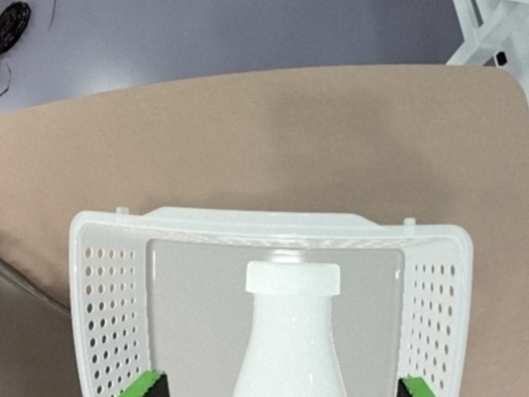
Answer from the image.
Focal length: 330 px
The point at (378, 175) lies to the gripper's right.
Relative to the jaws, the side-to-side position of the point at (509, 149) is 17.2 cm to the right.
